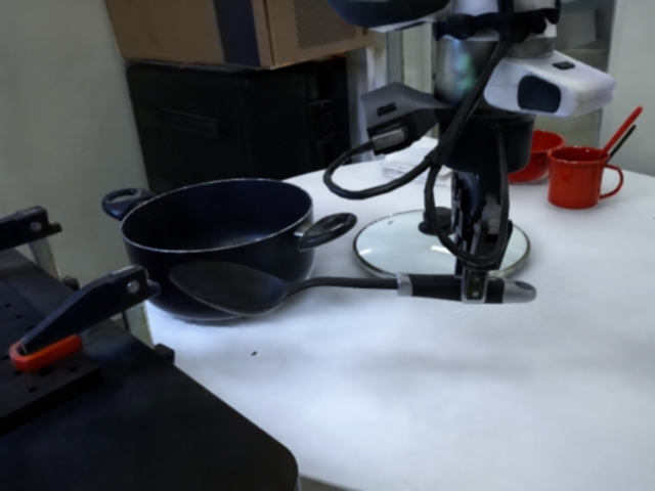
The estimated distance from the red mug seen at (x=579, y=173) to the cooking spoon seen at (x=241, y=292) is 0.59 meters.
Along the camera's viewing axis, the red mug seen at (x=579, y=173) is 0.88 meters out.
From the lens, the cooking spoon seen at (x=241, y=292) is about 0.56 meters away.
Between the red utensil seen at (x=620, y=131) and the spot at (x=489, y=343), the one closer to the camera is the spot at (x=489, y=343).
